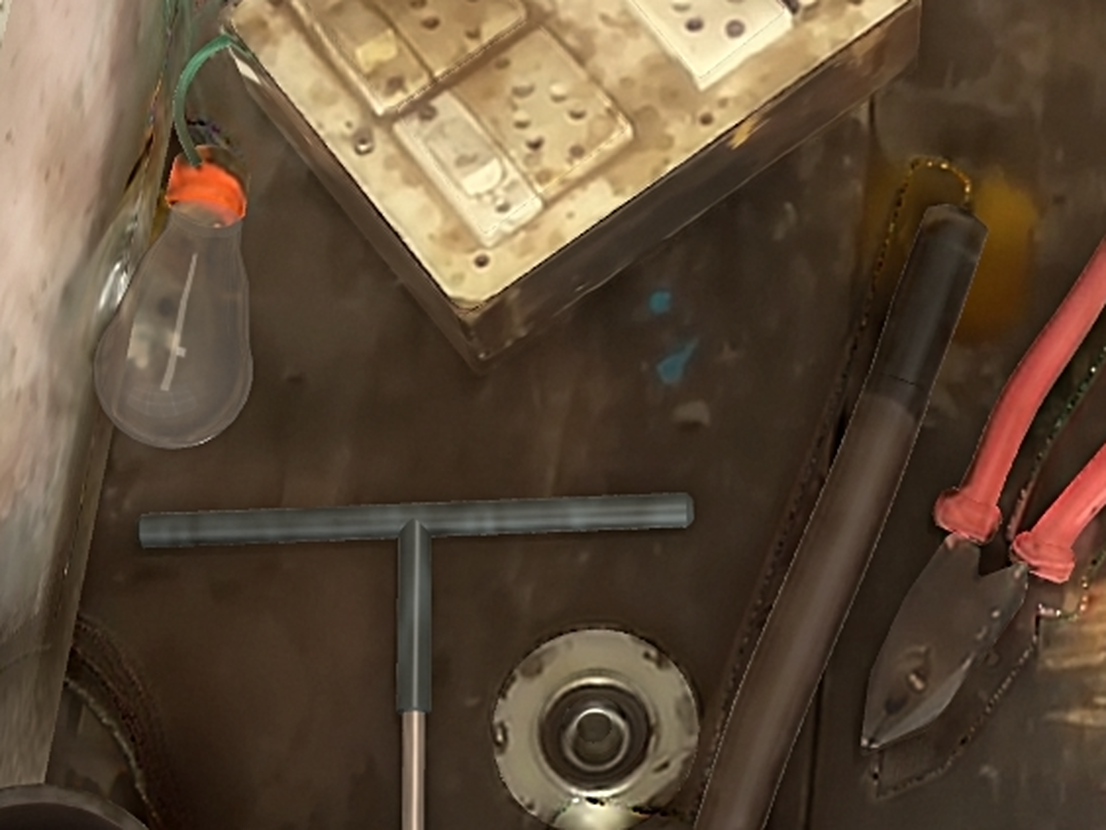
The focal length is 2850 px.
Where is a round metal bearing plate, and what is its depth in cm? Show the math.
Location: (589, 695)
Edges: (492, 729), (698, 729)
Size in the image = 698 - 492 = 206 px
Physical size ≈ 6.3 cm
Distance from the camera = focal length · physical size / size in the image = 2850 · 6.3 / 206 = 87.2 cm
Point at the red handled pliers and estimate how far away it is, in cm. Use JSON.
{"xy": [948, 599], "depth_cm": 88.1}
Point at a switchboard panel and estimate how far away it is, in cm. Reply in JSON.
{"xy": [575, 81], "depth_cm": 90.4}
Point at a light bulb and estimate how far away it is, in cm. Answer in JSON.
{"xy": [197, 295], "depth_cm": 89.1}
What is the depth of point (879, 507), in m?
0.887
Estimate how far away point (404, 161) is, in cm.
89.6
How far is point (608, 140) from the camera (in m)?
0.895
